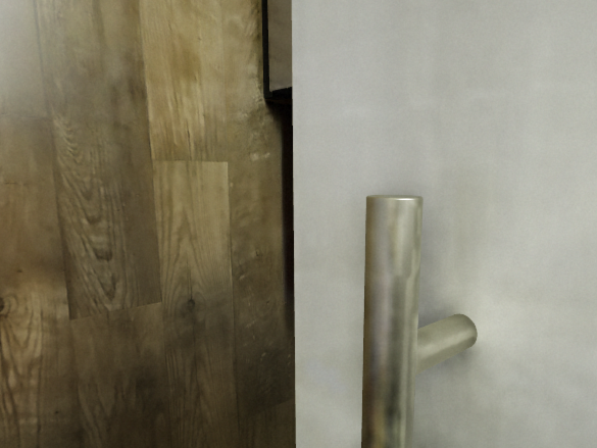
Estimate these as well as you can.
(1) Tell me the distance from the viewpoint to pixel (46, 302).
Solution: Pixel (46, 302) sits about 76.1 cm away.
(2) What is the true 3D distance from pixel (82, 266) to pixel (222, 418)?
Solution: 45.5 cm or so.
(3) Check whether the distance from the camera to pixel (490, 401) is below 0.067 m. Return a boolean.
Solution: false
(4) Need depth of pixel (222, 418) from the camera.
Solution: Roughly 98.2 cm from the viewpoint.
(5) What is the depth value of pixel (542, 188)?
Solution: Maybe 9.4 cm.
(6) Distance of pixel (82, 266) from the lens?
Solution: The depth is 78.9 cm.
